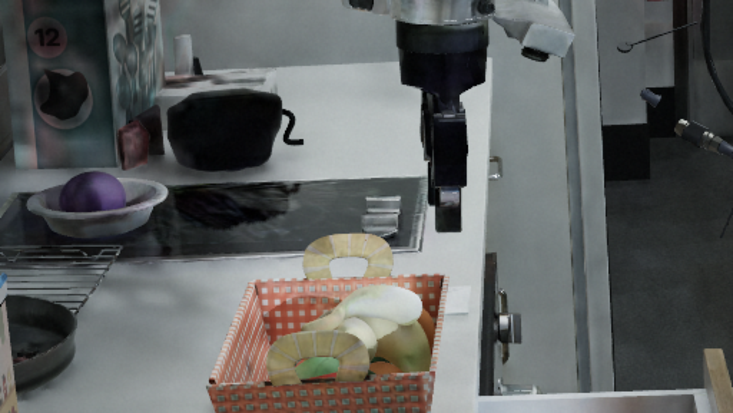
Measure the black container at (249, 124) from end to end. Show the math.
Real span ≈ 16.0 cm
Edges: (167, 136), (294, 123)
Span in the image = √((294 - 167)² + (136 - 123)²) = 128 px
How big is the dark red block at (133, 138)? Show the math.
Real span ≈ 5.7 cm
Edges: (132, 122), (137, 167)
Span in the image = √((137 - 132)² + (167 - 122)²) = 45 px
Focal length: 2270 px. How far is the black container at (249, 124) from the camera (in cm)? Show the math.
Depth = focal length · real span / span in the image = 2270 · 16.0 / 128 = 283.8 cm
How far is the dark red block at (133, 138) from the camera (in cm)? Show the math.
Depth = focal length · real span / span in the image = 2270 · 5.7 / 45 = 287.5 cm
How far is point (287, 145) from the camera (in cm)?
291.6
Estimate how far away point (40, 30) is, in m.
2.82
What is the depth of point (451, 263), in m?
2.38
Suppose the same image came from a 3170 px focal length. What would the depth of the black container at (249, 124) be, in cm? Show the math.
Depth = focal length · real span / span in the image = 3170 · 16.0 / 128 = 396.2 cm
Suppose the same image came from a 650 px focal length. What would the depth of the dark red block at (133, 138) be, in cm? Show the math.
Depth = focal length · real span / span in the image = 650 · 5.7 / 45 = 82.3 cm
